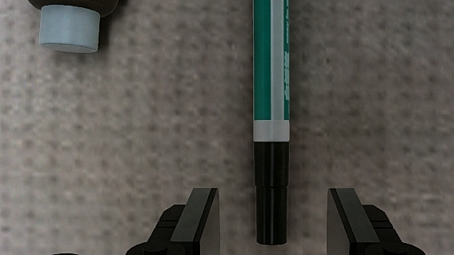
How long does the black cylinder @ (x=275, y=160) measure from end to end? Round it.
approx. 4 cm
